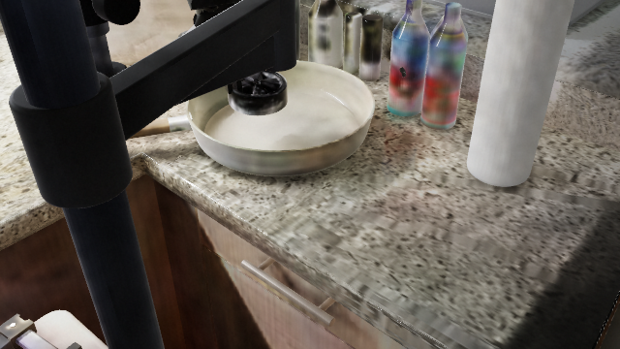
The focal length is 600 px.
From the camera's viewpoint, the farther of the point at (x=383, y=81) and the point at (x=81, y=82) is the point at (x=383, y=81).
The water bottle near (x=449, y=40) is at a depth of 0.862 m.
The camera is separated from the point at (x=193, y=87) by 0.374 m.
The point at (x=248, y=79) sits 0.880 m from the camera.
